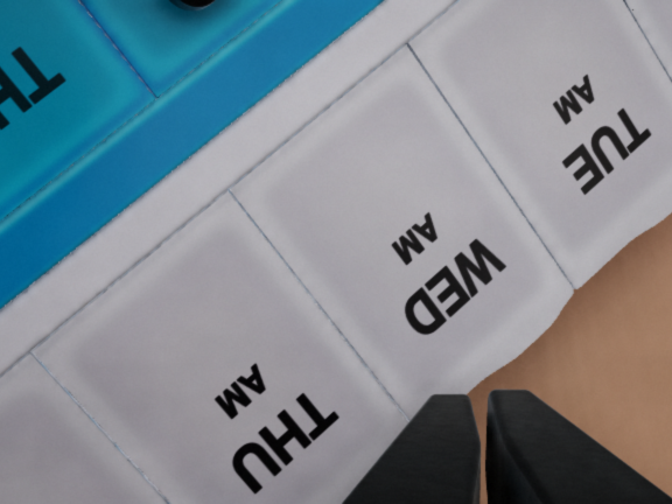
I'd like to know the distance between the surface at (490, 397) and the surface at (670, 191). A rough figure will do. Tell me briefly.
They're about 4 cm apart.

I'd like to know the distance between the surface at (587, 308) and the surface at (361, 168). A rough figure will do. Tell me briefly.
They're about 6 cm apart.

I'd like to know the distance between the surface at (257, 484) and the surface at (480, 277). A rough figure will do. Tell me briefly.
They're about 4 cm apart.

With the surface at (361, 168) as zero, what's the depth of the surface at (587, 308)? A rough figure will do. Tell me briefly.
The surface at (587, 308) sits 4 cm further back.

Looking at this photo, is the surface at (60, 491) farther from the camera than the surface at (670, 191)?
No.

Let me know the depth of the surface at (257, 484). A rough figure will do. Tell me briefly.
Maybe 11 cm.

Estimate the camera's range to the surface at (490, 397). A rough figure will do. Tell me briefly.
Approximately 10 cm.

